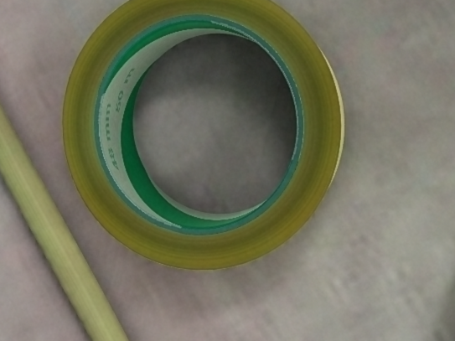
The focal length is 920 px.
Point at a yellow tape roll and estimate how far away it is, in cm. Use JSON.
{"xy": [118, 78], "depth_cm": 35.0}
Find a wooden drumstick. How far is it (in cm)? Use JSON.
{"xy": [9, 146], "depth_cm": 38.7}
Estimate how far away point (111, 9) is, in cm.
39.0
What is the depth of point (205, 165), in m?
0.38
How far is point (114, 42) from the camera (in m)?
0.34
